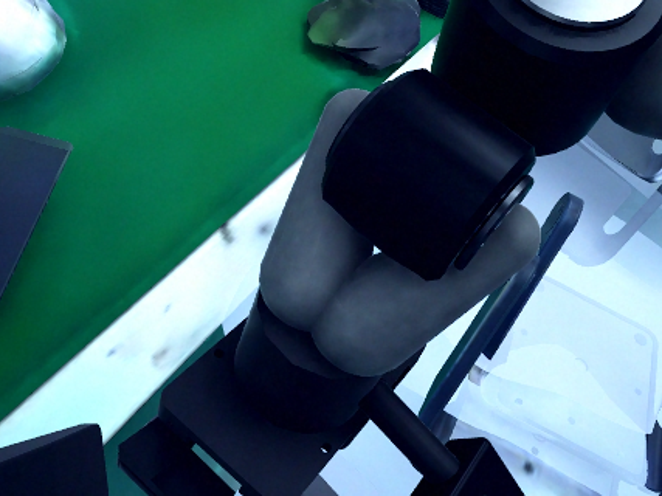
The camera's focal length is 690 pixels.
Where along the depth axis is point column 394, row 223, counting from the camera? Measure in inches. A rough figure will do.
8 inches
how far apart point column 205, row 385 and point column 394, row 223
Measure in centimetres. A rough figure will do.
11 centimetres
